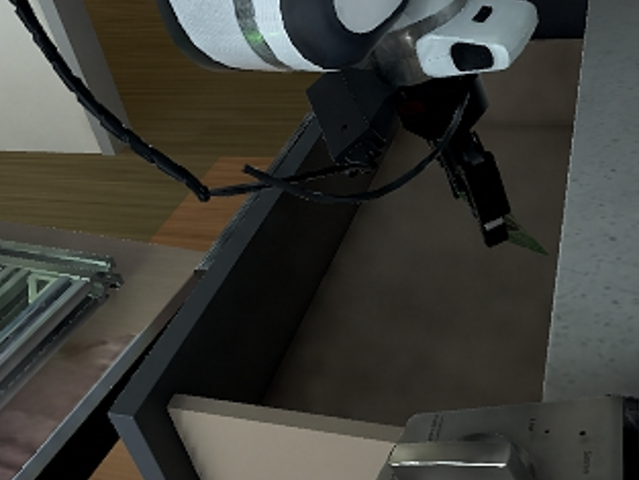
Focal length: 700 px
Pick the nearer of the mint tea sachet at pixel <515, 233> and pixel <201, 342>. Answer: pixel <201, 342>
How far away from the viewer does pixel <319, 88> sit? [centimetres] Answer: about 59.2 cm
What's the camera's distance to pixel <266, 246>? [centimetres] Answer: about 60.7 cm
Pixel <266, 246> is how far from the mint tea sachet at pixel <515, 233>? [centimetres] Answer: about 23.3 cm
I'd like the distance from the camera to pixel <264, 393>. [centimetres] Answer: about 62.1 cm
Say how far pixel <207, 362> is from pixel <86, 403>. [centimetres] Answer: about 18.2 cm
